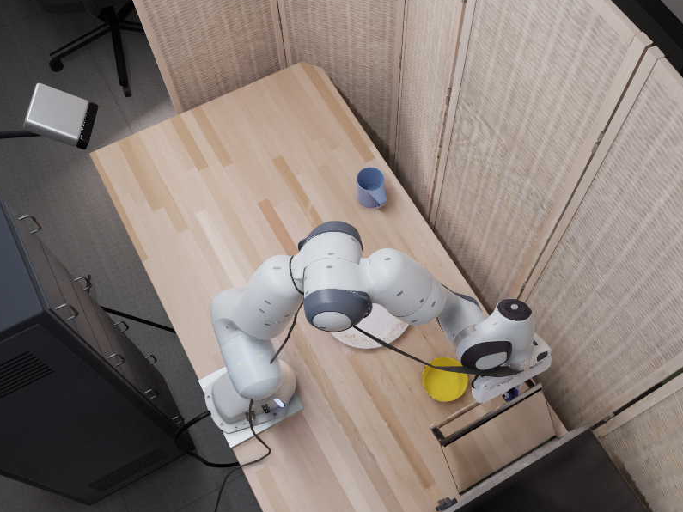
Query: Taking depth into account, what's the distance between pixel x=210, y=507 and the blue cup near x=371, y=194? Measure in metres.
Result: ~1.27 metres
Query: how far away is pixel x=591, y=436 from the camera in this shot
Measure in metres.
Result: ~1.57 metres
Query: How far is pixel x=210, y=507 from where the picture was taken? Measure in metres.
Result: ~2.50 metres
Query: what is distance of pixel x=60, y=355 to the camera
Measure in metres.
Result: ~1.52 metres
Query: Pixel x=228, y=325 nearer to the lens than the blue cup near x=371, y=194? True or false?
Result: true
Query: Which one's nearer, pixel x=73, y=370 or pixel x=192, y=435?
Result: pixel x=73, y=370
